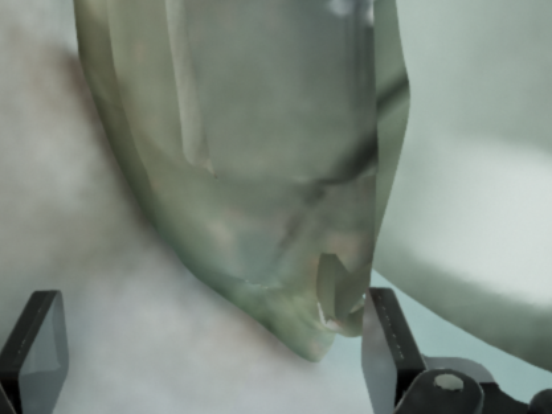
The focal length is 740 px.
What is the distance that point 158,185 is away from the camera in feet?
0.71

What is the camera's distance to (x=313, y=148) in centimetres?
16.8

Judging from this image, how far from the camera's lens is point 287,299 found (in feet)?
0.75

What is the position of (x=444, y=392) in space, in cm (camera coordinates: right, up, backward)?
(2.8, -3.1, -12.4)

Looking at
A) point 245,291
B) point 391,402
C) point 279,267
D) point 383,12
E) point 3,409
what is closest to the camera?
point 3,409

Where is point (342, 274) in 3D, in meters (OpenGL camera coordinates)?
(0.018, -0.019, -0.205)

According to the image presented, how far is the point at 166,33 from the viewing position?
0.542 ft

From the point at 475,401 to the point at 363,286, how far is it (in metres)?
0.09

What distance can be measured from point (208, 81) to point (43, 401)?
7.8cm

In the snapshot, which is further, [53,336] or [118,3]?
[118,3]

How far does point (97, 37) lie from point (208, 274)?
0.08 metres

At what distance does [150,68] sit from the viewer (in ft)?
0.58

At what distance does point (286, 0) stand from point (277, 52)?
12 mm

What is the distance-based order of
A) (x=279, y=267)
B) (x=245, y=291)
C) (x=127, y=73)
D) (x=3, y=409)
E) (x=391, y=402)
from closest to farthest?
(x=3, y=409) → (x=391, y=402) → (x=127, y=73) → (x=279, y=267) → (x=245, y=291)

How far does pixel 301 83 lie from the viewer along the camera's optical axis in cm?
15.9

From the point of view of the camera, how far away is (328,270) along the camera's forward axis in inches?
7.99

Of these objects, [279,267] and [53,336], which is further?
[279,267]

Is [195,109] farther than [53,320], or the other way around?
[195,109]

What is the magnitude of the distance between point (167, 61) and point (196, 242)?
0.07 meters

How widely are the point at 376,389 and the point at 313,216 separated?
50mm

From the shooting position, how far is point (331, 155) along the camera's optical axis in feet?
0.55

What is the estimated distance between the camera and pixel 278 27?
0.497 ft

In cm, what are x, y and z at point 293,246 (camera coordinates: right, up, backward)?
(0.5, -1.1, -20.0)
